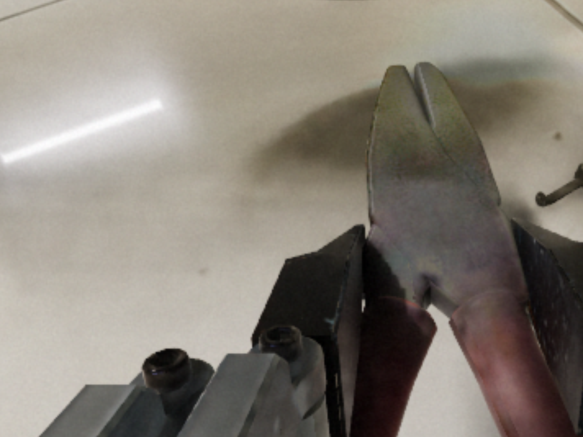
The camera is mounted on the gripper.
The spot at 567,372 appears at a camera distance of eight centimetres.
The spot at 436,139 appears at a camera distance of thirteen centimetres.
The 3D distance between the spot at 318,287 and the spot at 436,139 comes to six centimetres.
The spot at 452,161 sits thirteen centimetres from the camera.
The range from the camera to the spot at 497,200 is twelve centimetres.
